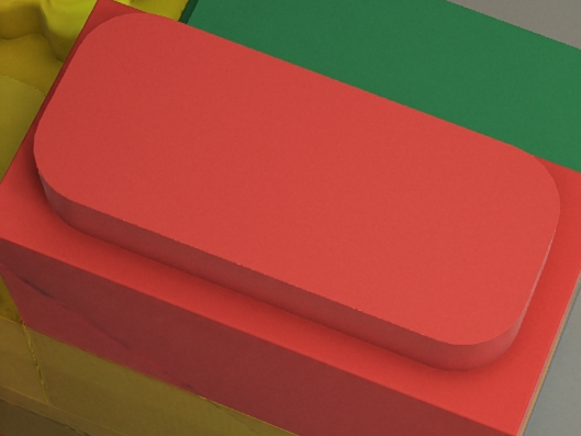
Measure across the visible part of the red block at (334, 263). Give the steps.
Actual size ≈ 29.5 cm
Opposite edges: (22, 141), (553, 349)
Size in the image = √((553 − 22)² + (349 − 141)²) = 570 px
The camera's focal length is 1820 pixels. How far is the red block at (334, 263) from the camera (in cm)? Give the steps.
Depth = focal length × actual size / size in the image = 1820 × 29.5 / 570 = 94.2 cm
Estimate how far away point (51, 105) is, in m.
0.94
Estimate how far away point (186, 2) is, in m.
1.19
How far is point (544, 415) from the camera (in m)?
1.57
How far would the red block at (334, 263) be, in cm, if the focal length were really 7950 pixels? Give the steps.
Depth = focal length × actual size / size in the image = 7950 × 29.5 / 570 = 411.4 cm
